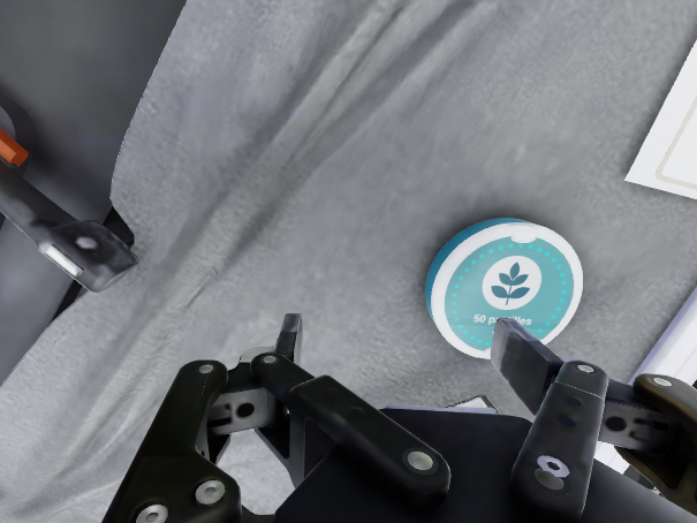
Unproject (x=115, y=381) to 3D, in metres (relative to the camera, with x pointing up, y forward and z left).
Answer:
(-0.074, 0.205, 0.143)

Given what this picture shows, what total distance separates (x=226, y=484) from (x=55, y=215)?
0.534 ft

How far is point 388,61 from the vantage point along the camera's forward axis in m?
0.178

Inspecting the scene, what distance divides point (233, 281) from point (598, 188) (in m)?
0.206

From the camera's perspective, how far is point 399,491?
0.216 ft

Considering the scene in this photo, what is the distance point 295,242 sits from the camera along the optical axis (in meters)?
0.201

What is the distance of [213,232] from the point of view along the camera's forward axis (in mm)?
188

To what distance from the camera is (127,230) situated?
20.7cm

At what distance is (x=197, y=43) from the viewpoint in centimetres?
16.4

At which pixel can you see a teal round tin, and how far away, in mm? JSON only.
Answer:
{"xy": [491, 259], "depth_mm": 189}

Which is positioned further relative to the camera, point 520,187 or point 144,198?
point 520,187

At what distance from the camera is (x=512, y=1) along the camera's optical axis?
0.576ft

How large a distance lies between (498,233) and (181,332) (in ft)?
0.621

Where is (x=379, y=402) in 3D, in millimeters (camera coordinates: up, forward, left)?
(-95, 235, -20)

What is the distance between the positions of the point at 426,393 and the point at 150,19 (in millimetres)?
255

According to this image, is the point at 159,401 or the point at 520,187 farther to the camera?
the point at 159,401

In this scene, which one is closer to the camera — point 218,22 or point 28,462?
point 218,22

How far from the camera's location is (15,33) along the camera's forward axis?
0.536 feet
